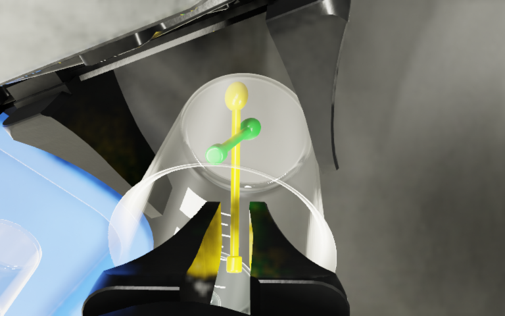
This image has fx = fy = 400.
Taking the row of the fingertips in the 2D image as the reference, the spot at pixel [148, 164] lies above it.
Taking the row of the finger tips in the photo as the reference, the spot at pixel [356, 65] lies above it.
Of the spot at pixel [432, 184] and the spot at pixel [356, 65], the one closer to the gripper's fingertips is the spot at pixel [356, 65].
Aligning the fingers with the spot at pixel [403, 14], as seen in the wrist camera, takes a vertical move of 3.3 inches up.
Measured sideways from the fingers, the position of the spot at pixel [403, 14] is 3.0 inches right.
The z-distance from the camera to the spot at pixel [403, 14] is 7.0 inches.
